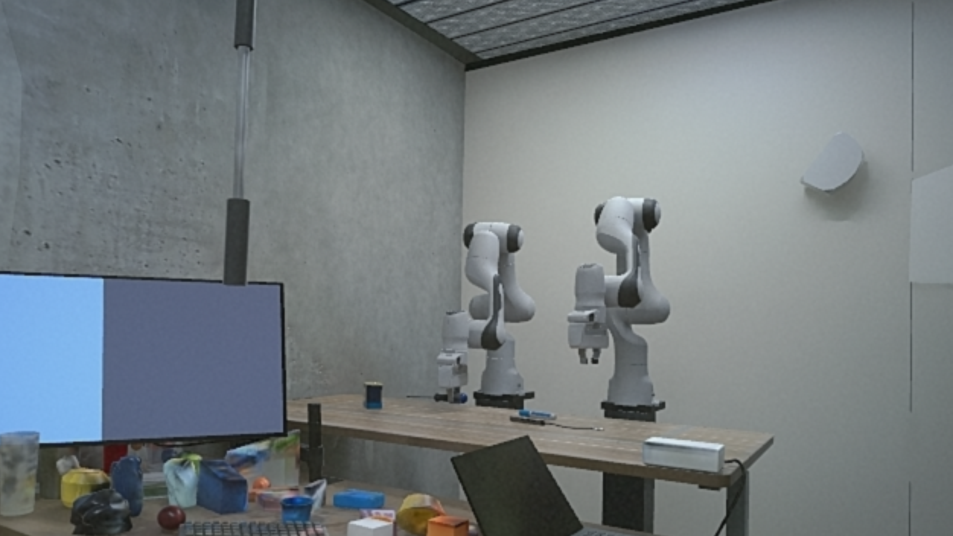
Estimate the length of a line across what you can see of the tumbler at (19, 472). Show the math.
Actual size ≈ 16.7 cm
Edge pixels: (19, 431), (19, 514)
Apparent size = 514 − 431 = 83 px
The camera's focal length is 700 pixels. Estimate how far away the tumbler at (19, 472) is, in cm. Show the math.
Depth = focal length × actual size / apparent size = 700 × 16.7 / 83 = 140.8 cm
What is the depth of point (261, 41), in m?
2.35
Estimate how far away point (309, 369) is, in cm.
255.2
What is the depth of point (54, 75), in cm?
176.8
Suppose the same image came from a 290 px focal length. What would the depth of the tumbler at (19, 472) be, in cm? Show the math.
Depth = focal length × actual size / apparent size = 290 × 16.7 / 83 = 58.3 cm
